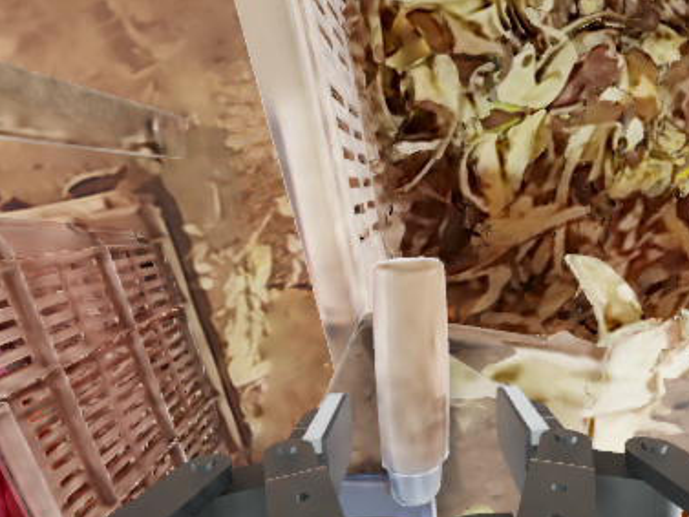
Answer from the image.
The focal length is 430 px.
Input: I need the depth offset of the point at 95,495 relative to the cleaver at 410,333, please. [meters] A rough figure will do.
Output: by 0.18 m
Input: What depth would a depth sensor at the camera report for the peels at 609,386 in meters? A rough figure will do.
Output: Around 0.15 m.
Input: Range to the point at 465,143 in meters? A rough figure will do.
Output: Close to 0.30 m.
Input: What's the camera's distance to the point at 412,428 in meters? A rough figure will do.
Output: It's roughly 0.15 m from the lens.
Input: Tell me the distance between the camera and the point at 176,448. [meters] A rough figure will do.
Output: It's 0.41 m away.
